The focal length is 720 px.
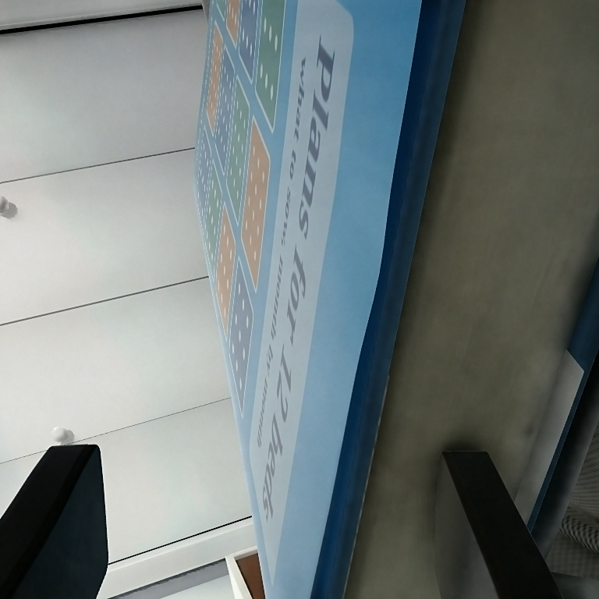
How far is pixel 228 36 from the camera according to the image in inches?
8.87

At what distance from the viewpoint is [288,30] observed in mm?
135

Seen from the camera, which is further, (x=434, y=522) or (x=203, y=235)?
(x=203, y=235)

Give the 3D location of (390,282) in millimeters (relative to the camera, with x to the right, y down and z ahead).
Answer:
(11, -2, 84)

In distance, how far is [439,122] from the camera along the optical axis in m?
0.075

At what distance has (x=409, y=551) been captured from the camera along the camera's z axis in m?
0.117

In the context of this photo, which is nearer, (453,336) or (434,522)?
(453,336)

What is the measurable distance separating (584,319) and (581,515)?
0.466ft

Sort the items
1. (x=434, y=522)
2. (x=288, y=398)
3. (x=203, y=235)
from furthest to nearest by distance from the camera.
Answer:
(x=203, y=235), (x=288, y=398), (x=434, y=522)

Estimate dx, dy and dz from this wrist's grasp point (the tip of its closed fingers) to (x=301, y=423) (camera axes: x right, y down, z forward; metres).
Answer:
(0.005, -0.010, 0.012)

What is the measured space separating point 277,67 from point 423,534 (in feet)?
0.307

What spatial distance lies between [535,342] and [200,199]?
208 mm

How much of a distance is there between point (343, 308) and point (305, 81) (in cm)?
4.5

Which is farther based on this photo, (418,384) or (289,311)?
(289,311)

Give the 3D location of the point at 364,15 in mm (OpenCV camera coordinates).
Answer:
(8, -34, 87)

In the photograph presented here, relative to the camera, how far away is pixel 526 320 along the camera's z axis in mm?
95

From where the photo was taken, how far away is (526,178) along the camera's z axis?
84 millimetres

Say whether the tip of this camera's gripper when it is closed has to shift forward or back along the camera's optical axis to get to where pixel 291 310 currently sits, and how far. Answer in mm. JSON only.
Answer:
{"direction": "forward", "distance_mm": 21}

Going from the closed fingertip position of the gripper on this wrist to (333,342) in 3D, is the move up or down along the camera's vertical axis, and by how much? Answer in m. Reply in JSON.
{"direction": "up", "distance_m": 0.025}

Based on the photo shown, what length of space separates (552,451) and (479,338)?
0.023 meters

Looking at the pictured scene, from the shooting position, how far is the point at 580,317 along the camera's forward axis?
0.316ft

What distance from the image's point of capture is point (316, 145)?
114 mm

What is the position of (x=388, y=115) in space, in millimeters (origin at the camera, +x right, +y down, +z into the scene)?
(10, -20, 78)

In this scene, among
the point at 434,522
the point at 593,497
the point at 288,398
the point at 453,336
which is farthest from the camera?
the point at 593,497

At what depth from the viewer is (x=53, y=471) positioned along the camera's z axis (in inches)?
3.85

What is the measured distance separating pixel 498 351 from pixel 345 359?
0.82 inches

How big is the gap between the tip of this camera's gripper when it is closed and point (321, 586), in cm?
1.9
